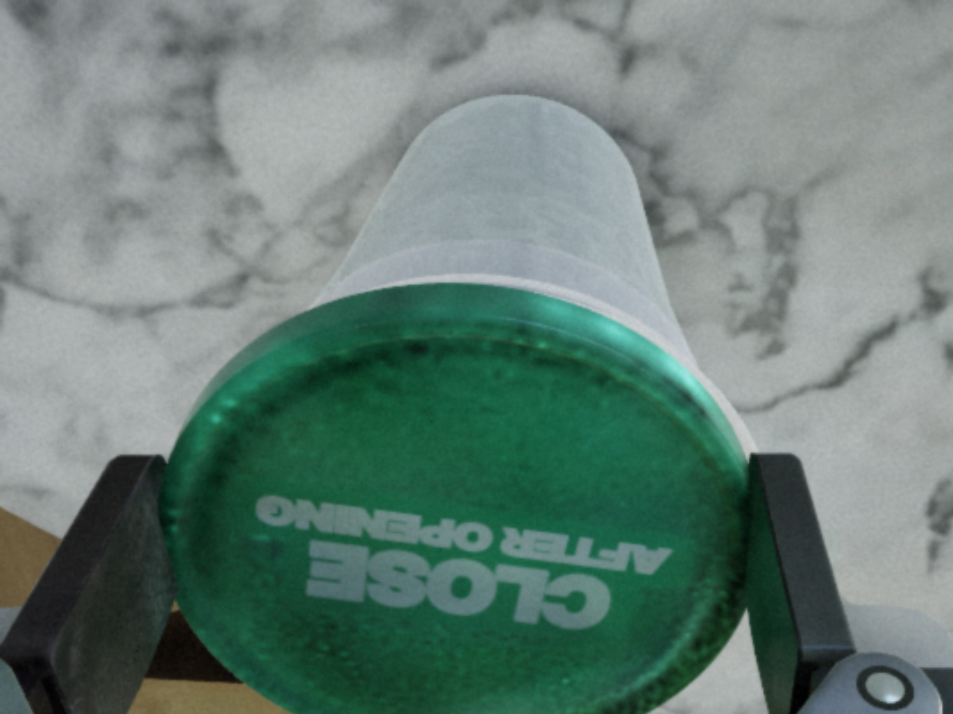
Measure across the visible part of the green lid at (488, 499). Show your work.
Actual size ≈ 8.1 cm
Edges: (157, 499), (752, 499)
Size in the image = 752 − 157 = 595 px
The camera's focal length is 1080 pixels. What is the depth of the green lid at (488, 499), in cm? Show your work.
Distance from the camera = focal length × actual size / size in the image = 1080 × 8.1 / 595 = 14.7 cm
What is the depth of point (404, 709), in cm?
17.4
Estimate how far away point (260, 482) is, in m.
0.148
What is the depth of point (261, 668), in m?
0.168
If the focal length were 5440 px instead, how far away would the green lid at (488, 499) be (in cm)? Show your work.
Distance from the camera = focal length × actual size / size in the image = 5440 × 8.1 / 595 = 74.1 cm
